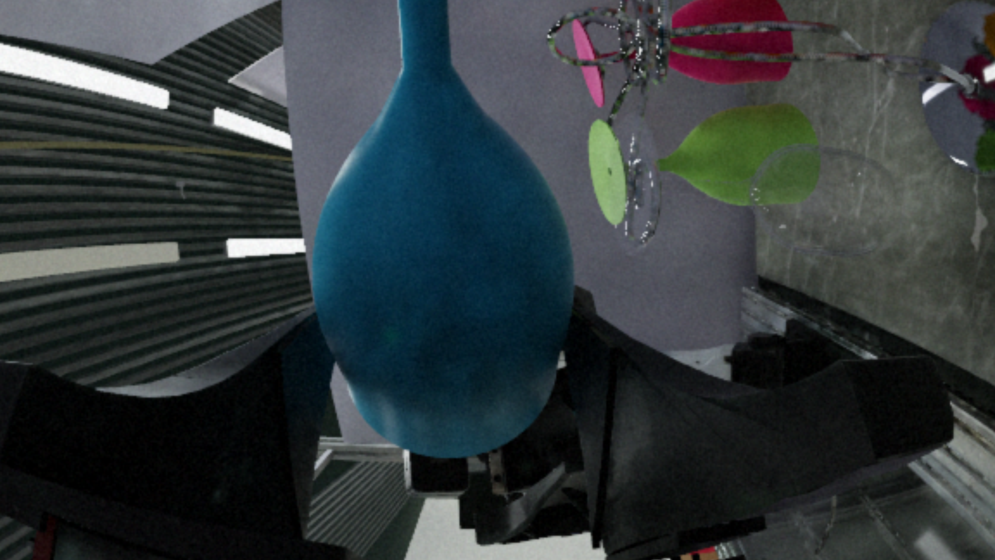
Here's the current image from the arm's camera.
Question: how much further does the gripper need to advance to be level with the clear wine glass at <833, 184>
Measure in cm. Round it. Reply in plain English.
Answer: Depth-wise, along the approach, the clear wine glass at <833, 184> lies in front of the fingers by 7 centimetres.

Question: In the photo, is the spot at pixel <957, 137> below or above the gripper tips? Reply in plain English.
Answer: The spot at pixel <957, 137> appears above the gripper tips in the photo.

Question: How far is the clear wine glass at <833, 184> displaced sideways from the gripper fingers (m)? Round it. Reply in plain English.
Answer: Measured left/right from the fingertips, the clear wine glass at <833, 184> sits 0.19 metres right.

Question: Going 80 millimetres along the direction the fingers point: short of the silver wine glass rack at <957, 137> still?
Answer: yes

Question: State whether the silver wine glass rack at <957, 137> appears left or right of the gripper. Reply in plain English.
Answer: To center on the silver wine glass rack at <957, 137>, the arm must translate right.

